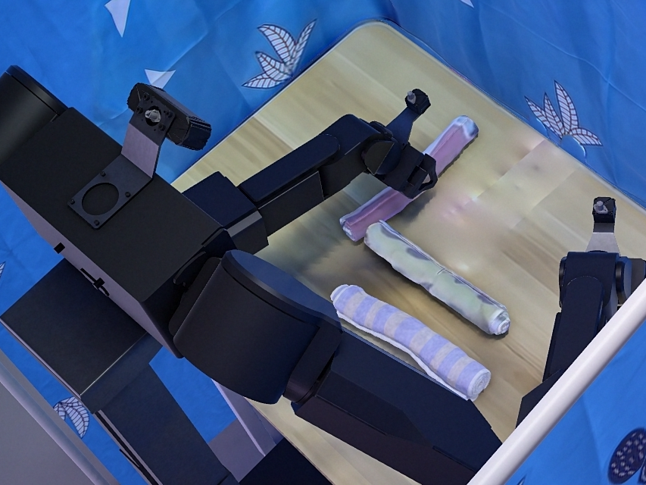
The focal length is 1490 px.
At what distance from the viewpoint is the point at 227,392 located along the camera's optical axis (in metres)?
2.671

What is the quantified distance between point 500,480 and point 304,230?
1.352 meters

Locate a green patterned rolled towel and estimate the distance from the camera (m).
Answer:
(477, 304), 2.068 m

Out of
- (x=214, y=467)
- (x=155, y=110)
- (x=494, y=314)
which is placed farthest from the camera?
(x=494, y=314)

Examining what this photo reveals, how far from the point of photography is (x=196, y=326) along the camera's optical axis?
1418 millimetres

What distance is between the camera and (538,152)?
2.223 meters

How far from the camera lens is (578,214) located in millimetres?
2147

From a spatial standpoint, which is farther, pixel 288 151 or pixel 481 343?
pixel 288 151

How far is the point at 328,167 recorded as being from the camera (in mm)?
2015

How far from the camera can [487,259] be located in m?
2.144

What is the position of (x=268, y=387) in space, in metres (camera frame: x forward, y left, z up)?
(1.419, 0.052, -0.138)

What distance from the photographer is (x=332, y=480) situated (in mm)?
2016

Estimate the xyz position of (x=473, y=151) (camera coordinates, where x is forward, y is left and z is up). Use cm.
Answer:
(225.4, -22.9, 13.9)

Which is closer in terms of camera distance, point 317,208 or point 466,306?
point 466,306

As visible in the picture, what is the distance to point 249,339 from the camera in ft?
4.576

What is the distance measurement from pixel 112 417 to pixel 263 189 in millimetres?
483

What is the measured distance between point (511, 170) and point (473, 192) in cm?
6.5

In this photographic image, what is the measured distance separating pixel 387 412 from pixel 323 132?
2.271 feet
